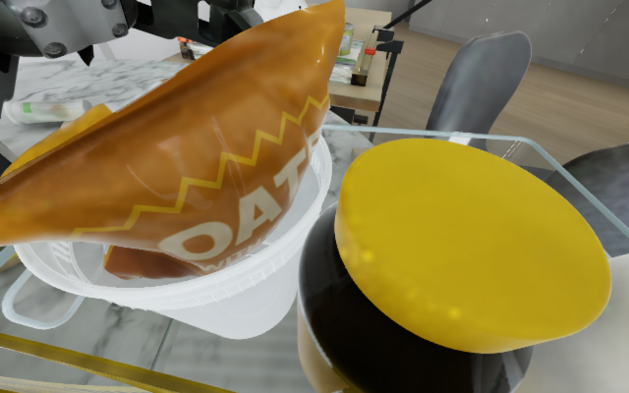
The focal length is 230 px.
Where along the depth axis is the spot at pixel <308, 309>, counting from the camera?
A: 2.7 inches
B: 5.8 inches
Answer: A
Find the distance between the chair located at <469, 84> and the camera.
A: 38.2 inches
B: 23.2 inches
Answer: B
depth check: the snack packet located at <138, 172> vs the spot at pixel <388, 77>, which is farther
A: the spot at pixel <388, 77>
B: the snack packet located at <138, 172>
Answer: A
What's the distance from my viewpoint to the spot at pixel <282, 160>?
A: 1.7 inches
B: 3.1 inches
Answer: B
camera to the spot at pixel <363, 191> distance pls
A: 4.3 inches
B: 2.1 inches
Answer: B
